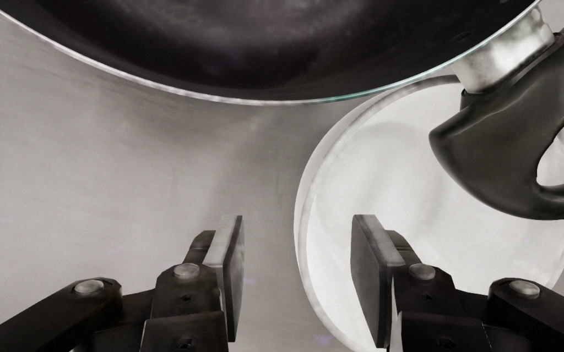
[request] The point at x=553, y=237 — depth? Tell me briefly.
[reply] Looks like 7.9 inches.
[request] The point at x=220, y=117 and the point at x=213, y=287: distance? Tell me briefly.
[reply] 5.9 inches
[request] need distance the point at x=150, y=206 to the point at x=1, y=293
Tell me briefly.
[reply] Roughly 3.5 inches.
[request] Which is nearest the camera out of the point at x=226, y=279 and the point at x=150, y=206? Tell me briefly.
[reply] The closer one is the point at x=226, y=279.
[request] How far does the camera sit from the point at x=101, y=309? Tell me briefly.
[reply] 3.1 inches, roughly.
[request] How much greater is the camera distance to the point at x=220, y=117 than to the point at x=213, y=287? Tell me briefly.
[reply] 5.5 inches farther.
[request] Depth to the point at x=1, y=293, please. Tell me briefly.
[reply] About 8.8 inches from the camera.
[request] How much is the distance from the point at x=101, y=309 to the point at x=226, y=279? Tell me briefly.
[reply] That's roughly 1.1 inches.
